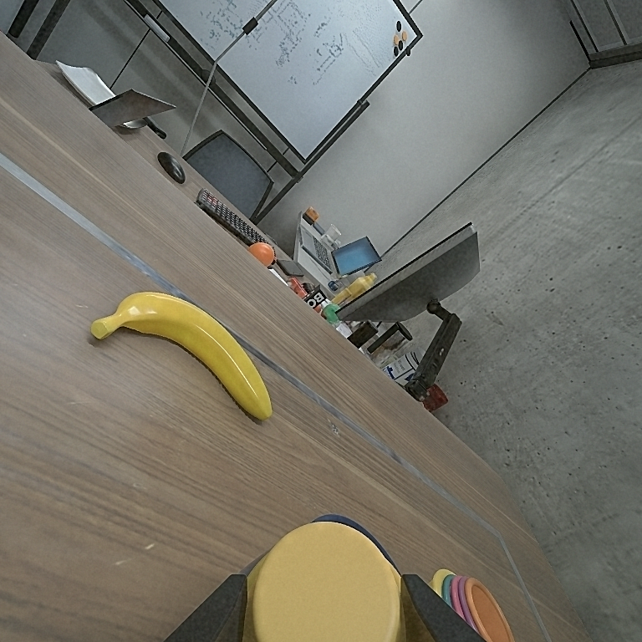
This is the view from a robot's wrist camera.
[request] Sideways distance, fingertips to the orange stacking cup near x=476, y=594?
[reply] 136 millimeters to the right
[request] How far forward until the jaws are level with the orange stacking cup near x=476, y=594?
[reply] 223 millimeters
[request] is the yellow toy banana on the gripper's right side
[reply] No
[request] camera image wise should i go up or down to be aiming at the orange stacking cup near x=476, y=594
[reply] Down
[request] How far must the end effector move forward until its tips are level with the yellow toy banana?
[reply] 240 millimeters
